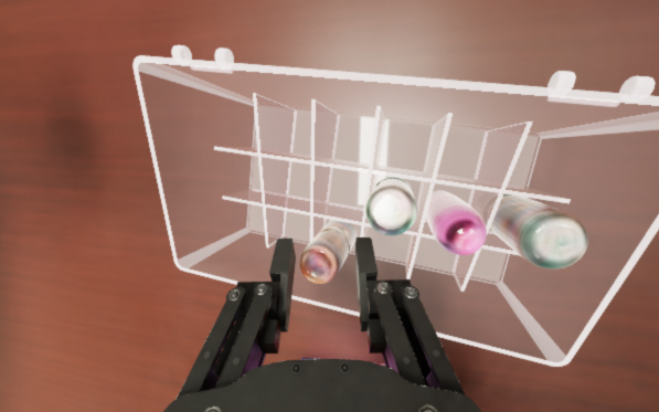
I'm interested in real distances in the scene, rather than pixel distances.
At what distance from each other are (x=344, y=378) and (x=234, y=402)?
3.2cm

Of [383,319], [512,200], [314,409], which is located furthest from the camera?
[512,200]

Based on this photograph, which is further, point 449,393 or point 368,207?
point 368,207

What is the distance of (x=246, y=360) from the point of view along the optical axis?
92 mm

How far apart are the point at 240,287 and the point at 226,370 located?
2.9 cm

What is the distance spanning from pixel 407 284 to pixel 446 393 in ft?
0.130

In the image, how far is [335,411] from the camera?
0.079 metres

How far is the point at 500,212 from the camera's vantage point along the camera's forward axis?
0.126 meters

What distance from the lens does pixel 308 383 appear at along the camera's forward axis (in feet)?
0.278

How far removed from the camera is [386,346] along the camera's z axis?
10.1 centimetres

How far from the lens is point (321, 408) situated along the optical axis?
8.0 cm

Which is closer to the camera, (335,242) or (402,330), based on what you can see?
(402,330)

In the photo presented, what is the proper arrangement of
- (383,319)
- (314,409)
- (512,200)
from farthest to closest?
1. (512,200)
2. (383,319)
3. (314,409)

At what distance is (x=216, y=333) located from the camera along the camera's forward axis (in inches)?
3.89

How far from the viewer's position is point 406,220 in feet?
0.374

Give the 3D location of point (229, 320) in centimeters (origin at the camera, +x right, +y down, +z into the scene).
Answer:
(-3.6, 4.1, 10.2)

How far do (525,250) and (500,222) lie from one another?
0.022m

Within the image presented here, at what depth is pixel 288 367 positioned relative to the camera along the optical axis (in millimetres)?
88

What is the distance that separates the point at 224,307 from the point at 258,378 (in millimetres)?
30

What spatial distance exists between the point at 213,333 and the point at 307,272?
4.9 cm

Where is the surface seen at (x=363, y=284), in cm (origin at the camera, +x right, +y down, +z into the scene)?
(1.4, 3.2, 11.7)

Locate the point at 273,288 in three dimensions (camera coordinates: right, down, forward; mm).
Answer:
(-23, 34, 115)
